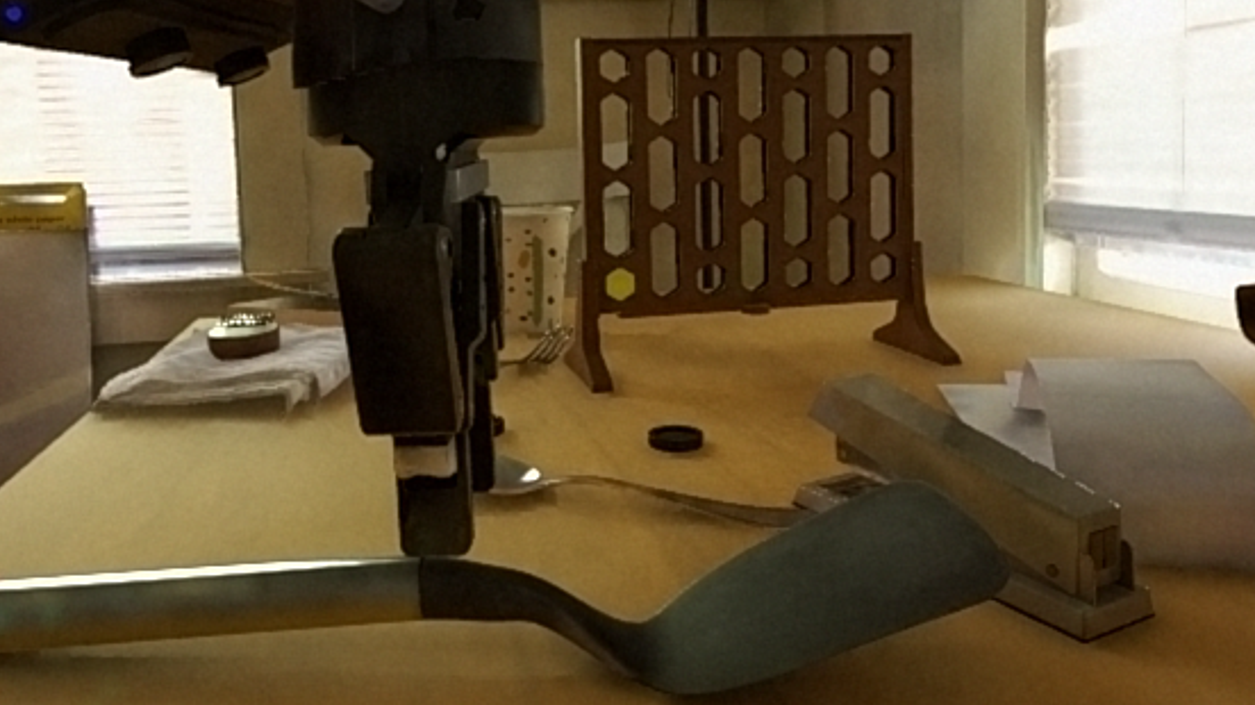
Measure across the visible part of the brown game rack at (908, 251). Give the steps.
Physical size ~ 25.9 cm
Edge pixels: (582, 216), (913, 190)
Apparent size = sqrt((913 - 582)**2 + (216 - 190)**2) = 332 px
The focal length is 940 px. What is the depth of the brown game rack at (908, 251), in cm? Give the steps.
Distance = focal length * physical size / apparent size = 940 * 25.9 / 332 = 73.3 cm
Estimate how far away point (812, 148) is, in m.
0.70
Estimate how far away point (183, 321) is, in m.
1.69
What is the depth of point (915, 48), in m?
1.31
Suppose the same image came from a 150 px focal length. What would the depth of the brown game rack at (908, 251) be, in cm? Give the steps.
Distance = focal length * physical size / apparent size = 150 * 25.9 / 332 = 11.7 cm
